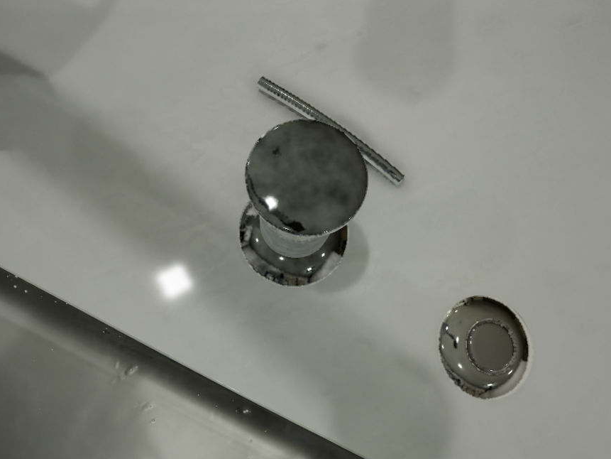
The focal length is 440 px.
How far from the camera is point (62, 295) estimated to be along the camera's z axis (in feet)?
0.629

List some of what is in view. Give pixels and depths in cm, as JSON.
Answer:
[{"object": "round chrome disc", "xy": [485, 344], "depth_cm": 19.6}, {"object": "thin chrome rod", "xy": [299, 105], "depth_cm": 21.6}, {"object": "flanged chrome cylinder", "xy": [319, 184], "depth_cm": 13.2}]

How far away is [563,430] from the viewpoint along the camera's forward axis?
198 mm

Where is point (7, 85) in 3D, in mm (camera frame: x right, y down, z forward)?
(-139, -67, 211)

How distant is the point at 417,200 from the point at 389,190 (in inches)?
0.60

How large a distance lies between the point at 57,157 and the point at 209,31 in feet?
0.317

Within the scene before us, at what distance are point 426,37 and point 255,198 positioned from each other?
0.170 meters

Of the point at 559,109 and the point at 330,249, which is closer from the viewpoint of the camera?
the point at 330,249

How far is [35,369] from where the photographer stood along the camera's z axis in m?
0.403

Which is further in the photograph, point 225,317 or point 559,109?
point 559,109

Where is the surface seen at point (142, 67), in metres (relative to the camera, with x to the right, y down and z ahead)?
(-0.080, -0.080, 0.220)

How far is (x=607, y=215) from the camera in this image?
226 millimetres

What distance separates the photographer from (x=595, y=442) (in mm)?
198

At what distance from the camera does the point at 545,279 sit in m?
0.214

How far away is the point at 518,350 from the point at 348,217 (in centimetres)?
12.3

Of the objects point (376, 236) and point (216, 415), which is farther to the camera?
point (216, 415)

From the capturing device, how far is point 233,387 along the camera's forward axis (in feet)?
0.621

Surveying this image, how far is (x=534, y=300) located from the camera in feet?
0.693
